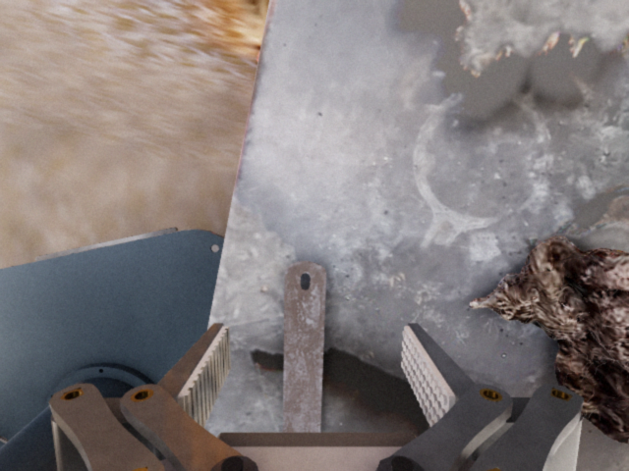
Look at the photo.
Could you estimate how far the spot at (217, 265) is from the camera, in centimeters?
About 48.8 centimeters.
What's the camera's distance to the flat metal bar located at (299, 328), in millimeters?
Somewhere near 204 millimeters.
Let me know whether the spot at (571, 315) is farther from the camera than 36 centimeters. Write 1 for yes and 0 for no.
0
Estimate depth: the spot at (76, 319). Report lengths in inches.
It's 19.7 inches away.
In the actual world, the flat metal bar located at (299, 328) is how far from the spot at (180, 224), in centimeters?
The distance is about 60.2 centimeters.
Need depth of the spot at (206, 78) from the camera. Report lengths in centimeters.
Depth: 68.0 centimeters.
